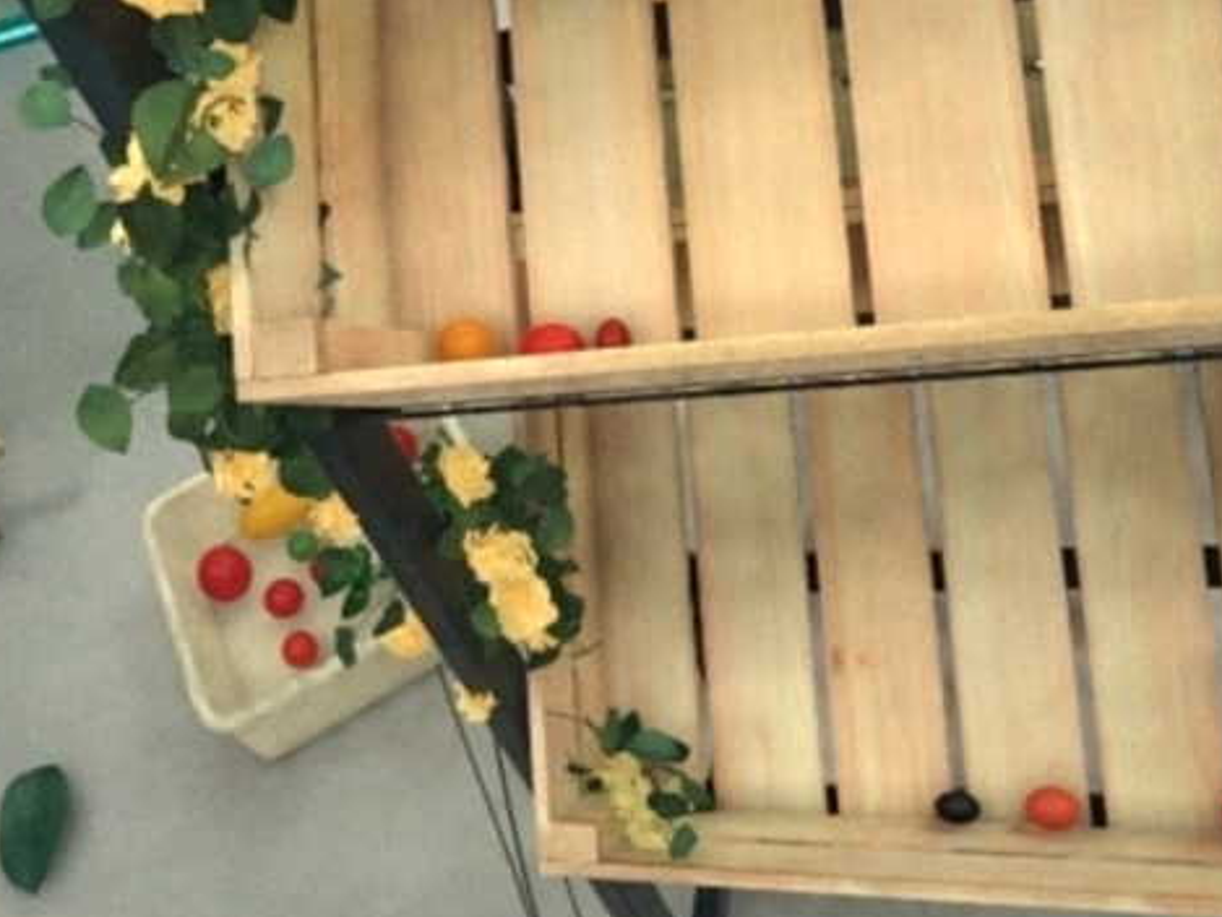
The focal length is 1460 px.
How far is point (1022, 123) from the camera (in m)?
0.573
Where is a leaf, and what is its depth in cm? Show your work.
Pixel: (35, 816)
Edges: (8, 880), (48, 766)
Apparent span = √((48 - 8)² + (880 - 766)²) = 121 px
True span ≈ 12.5 cm
Distance = focal length · true span / apparent span = 1460 · 12.5 / 121 = 150.8 cm
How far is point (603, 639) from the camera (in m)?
0.948
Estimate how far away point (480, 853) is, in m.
1.339
